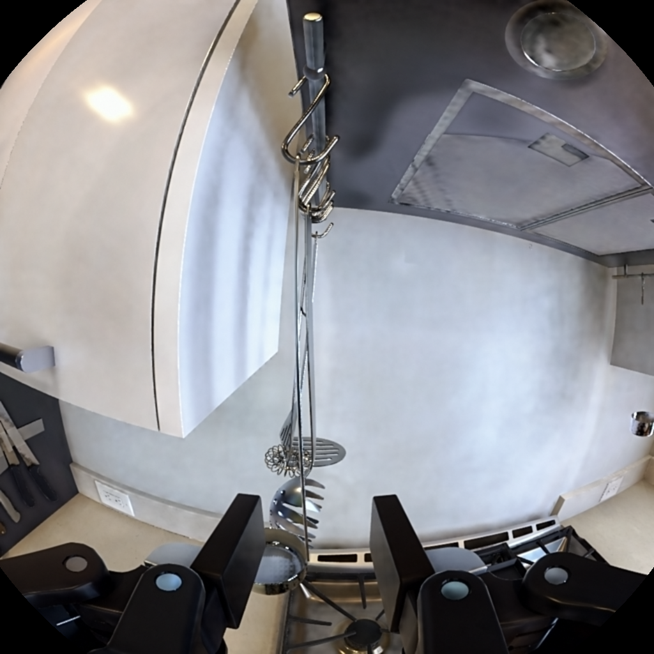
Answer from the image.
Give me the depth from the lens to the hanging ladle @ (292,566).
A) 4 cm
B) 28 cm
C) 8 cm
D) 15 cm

D

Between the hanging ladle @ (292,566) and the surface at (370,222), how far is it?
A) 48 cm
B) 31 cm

A

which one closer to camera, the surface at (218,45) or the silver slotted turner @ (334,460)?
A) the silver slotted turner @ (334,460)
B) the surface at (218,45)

B

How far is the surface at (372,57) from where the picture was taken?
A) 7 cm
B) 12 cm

B

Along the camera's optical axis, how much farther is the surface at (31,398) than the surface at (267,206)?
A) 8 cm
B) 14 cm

A

